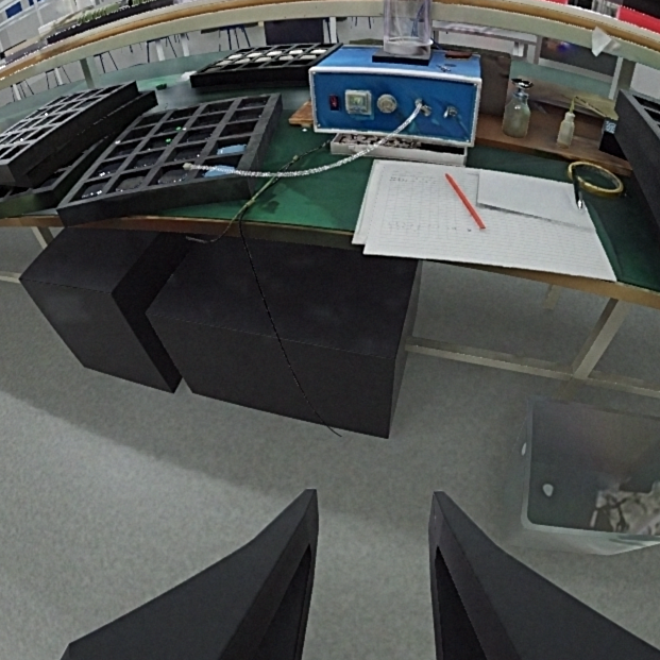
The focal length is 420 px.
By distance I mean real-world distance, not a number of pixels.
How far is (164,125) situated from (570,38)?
2.398 feet

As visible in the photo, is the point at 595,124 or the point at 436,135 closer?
the point at 436,135

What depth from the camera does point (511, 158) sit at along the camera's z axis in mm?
590

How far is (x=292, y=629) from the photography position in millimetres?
77

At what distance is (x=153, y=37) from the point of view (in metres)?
0.646

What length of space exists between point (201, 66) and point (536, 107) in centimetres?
105.7

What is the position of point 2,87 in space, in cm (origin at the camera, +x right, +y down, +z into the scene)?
(-91.2, -67.8, 78.3)

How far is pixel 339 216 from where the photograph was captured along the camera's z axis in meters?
0.500

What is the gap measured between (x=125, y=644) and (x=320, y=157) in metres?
0.647

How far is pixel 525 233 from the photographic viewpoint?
0.457m

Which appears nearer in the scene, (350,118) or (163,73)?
(350,118)

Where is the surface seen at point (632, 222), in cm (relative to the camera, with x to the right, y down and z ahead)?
(42.7, -15.9, 47.6)

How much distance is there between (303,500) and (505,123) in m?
0.710

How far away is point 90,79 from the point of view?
46.66 inches

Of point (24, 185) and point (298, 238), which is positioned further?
point (24, 185)

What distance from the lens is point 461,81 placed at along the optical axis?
476 millimetres

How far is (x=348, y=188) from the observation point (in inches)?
21.35

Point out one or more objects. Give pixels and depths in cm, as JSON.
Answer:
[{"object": "record form", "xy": [412, 214], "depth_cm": 48.9}, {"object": "clear jar", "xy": [401, 5], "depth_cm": 46.4}]
